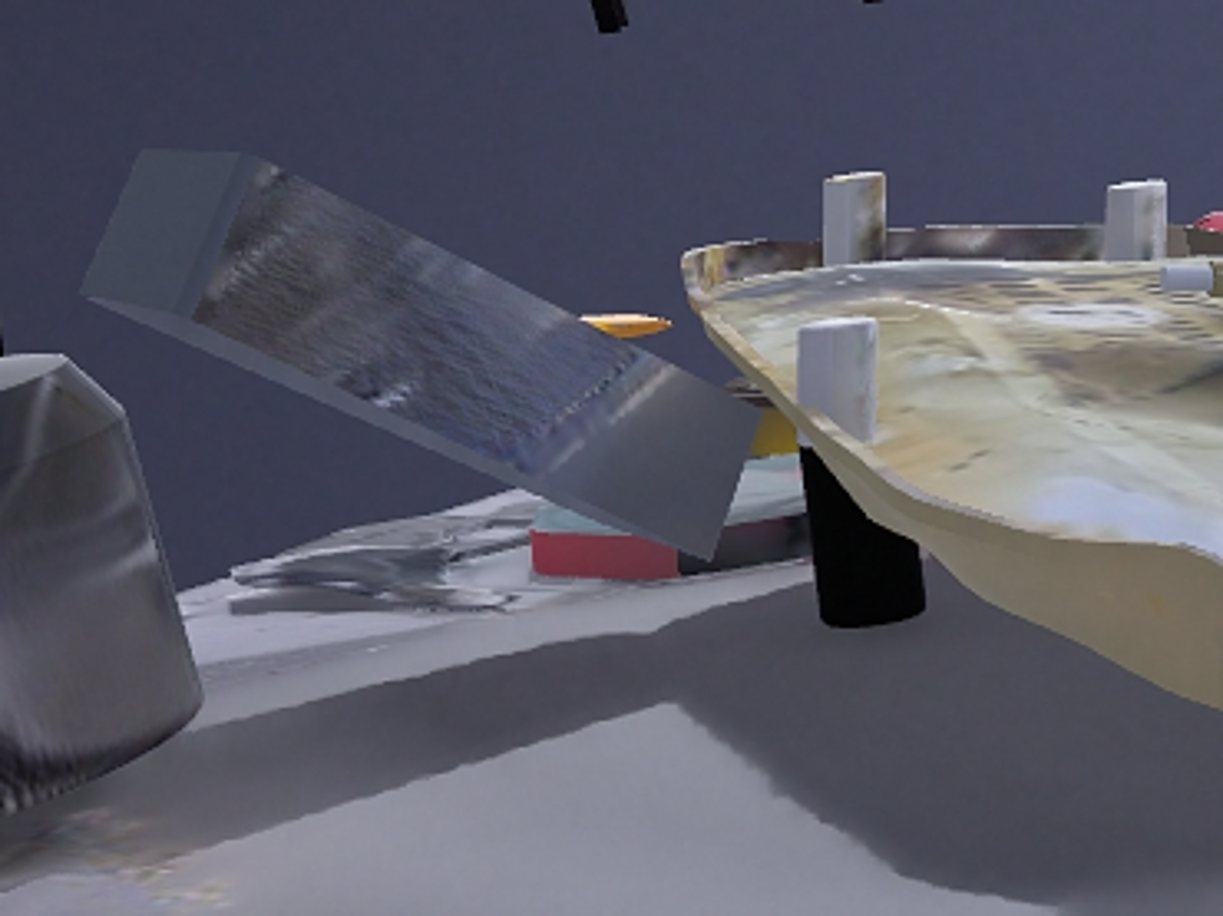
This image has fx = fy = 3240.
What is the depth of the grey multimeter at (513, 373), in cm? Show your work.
True size: about 14.5 cm
Edges: (112, 213), (743, 466)
Size in the image = sqrt((743 - 112)^2 + (466 - 213)^2) = 680 px
Depth = focal length * true size / size in the image = 3240 * 14.5 / 680 = 69.1 cm
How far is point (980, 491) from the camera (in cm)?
58.1
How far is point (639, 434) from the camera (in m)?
0.685
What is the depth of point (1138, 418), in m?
0.645
